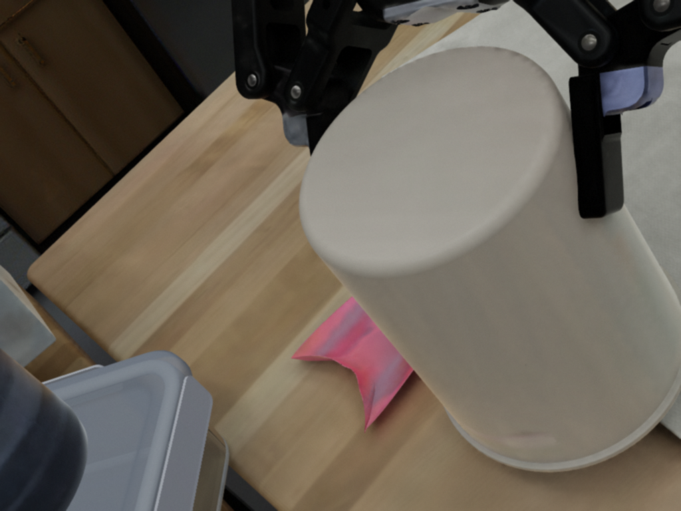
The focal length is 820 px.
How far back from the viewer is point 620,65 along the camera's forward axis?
209 mm

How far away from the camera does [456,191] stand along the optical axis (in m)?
0.213

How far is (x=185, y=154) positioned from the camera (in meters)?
0.665

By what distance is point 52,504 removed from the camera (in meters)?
0.345

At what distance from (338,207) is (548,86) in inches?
2.60

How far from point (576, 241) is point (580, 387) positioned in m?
0.055

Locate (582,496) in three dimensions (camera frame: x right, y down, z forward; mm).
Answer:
(93, 92, 313)

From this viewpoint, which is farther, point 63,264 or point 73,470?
point 63,264

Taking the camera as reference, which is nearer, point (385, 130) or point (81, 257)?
point (385, 130)

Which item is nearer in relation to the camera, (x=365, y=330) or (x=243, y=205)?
(x=365, y=330)

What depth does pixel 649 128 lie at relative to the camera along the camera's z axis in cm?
41.3

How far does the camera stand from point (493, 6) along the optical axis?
0.238 metres

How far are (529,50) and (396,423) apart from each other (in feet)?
0.858

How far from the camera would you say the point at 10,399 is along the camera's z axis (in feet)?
1.099

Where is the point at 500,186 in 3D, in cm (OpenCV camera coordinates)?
(4.0, -1.7, 20.6)

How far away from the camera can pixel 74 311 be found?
0.583m

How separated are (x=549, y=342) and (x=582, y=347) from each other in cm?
1.3
